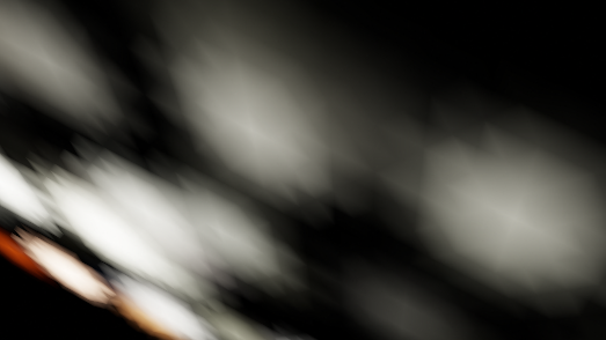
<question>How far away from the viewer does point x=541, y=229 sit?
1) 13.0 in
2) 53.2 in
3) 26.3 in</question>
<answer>1</answer>
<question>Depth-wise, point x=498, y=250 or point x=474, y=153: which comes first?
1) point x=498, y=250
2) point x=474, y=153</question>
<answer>2</answer>
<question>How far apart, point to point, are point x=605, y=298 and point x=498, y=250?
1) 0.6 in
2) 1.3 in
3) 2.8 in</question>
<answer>3</answer>
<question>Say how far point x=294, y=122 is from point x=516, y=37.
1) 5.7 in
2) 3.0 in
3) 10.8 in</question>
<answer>1</answer>
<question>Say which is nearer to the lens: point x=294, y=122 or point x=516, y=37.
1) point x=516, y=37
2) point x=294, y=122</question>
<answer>1</answer>
